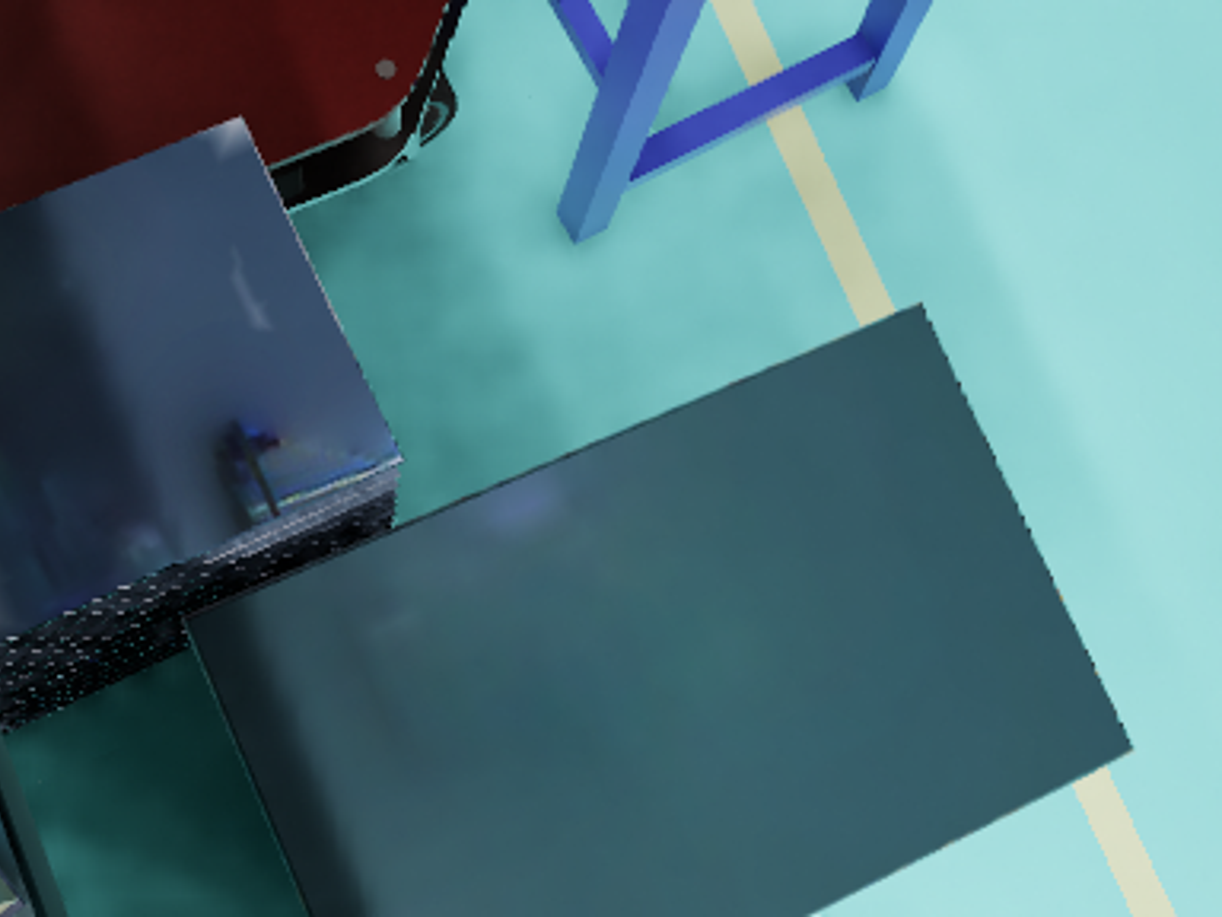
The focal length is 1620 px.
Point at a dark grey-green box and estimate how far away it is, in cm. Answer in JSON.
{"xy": [717, 600], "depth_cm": 90.0}
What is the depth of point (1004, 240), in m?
1.40
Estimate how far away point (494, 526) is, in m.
0.89
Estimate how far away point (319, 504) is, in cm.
84.8
